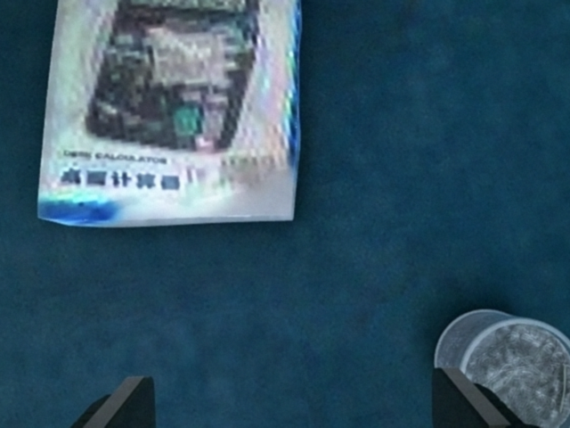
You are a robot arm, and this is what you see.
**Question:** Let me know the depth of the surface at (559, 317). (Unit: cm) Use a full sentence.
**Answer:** Looking through the camera, the surface at (559, 317) is about 24.6 centimetres away.

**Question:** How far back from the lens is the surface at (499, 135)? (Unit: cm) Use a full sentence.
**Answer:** Looking through the camera, the surface at (499, 135) is about 25.7 centimetres away.

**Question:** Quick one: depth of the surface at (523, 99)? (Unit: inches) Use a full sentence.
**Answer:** The surface at (523, 99) has a depth from the camera of 10.2 inches.

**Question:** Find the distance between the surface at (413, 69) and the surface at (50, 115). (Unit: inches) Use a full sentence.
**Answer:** The actual distance between the surface at (413, 69) and the surface at (50, 115) is close to 7.8 inches.

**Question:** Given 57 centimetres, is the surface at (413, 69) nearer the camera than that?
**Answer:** yep

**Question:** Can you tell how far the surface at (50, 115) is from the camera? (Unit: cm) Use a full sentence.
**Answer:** Along the camera's viewing axis, the surface at (50, 115) is 23.3 centimetres out.

